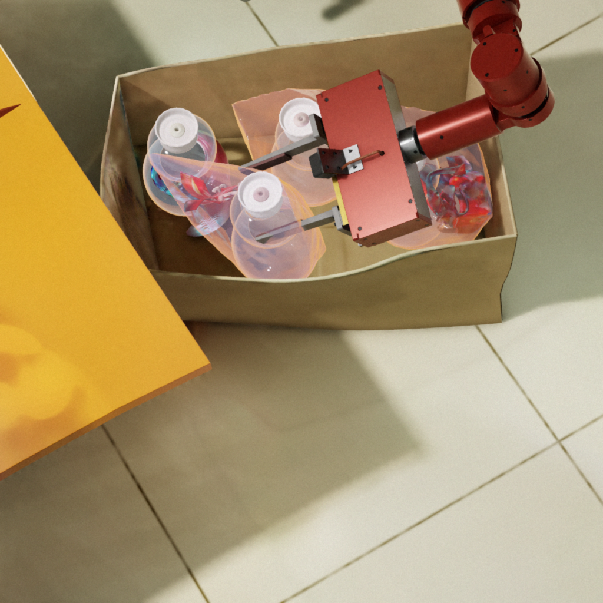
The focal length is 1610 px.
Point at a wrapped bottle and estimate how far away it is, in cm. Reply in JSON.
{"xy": [244, 200], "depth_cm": 166.1}
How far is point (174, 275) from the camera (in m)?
1.66
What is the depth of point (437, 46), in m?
1.79
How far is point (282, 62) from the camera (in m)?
1.77
